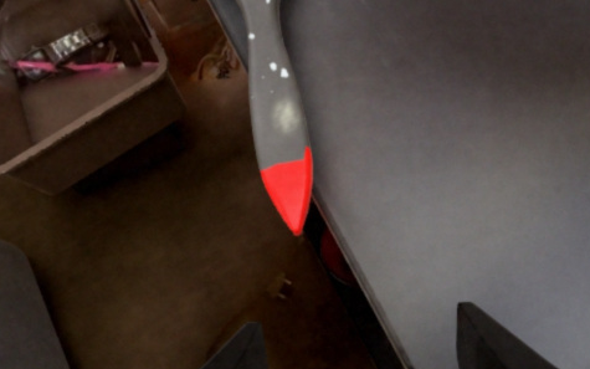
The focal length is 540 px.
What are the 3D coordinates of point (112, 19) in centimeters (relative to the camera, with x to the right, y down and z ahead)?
(-23.0, -20.9, 68.5)

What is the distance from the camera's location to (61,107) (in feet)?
2.125

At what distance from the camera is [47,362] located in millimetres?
553

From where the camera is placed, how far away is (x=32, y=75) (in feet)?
2.172

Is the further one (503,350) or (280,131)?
(280,131)

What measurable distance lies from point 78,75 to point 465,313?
650mm

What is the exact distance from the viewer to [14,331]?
0.527 meters

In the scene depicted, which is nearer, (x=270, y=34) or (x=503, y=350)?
(x=503, y=350)

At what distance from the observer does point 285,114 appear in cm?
17.9

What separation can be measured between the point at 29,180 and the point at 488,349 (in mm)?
562

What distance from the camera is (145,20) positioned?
55.9 cm

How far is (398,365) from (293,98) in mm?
410

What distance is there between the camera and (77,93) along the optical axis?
652 millimetres

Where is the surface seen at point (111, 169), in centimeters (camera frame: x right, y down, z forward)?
(-22.9, -1.9, 68.9)

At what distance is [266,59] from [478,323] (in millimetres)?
122

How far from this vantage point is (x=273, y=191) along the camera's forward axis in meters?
0.171

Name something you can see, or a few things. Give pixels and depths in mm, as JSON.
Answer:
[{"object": "metal wristwatch", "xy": [46, 60], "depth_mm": 660}, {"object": "dark plastic box", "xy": [39, 145], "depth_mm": 522}]

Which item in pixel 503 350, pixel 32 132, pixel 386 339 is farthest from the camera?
pixel 32 132
